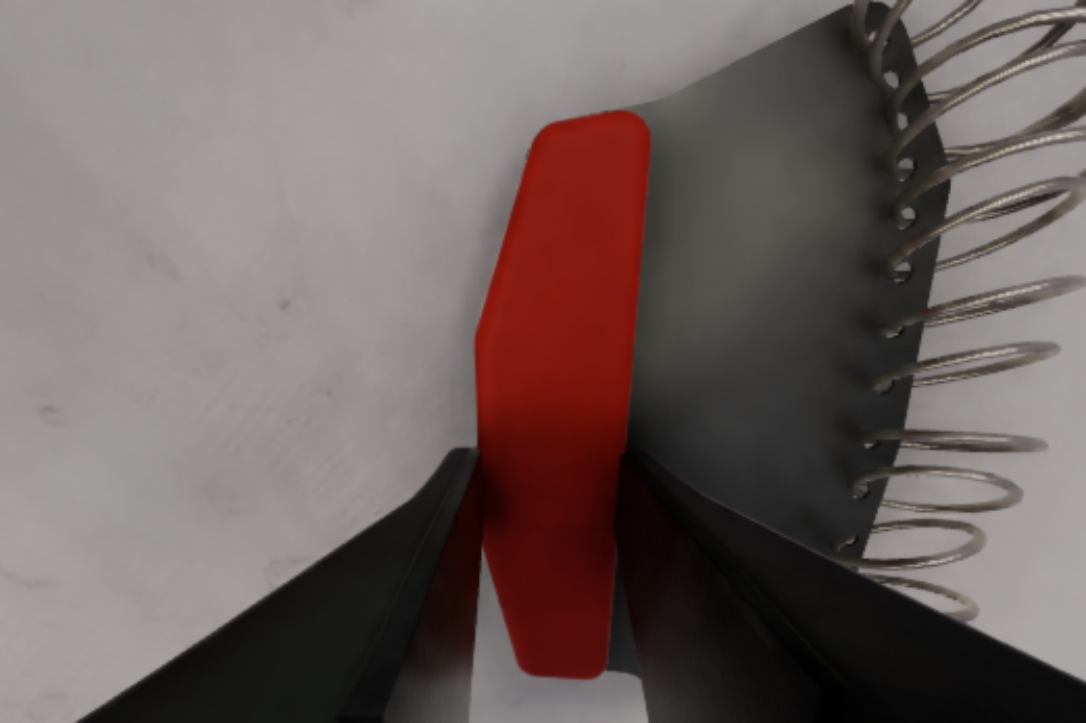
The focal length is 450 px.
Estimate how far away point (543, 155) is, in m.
0.070
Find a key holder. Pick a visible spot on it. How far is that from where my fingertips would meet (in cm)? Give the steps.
Where the fingertips would meet: at (549, 519), depth ~ 9.5 cm
Key holder: at (770, 263), depth ~ 8.2 cm
Forward = object depth - fingertip depth = 8.2 - 9.5 = -1.3 cm
Right of the fingertips ~ 3.9 cm
Down from the fingertips ~ -5.1 cm
Distance = sqrt(forward**2 + right**2 + down**2) = sqrt((-1.3)**2 + 3.9**2 + (-5.1)**2) = 6.6 cm
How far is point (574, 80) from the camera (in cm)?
10.0
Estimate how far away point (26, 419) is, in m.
0.125
